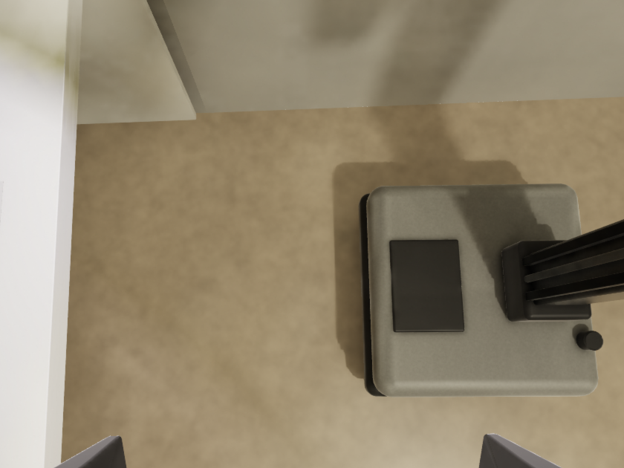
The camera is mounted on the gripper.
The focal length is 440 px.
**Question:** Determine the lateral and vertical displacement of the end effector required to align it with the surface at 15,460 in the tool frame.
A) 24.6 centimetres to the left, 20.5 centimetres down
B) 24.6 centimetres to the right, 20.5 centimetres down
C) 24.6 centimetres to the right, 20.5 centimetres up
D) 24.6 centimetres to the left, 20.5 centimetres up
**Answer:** A)

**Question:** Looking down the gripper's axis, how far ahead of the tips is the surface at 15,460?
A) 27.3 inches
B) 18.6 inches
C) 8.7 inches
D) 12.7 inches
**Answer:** C)

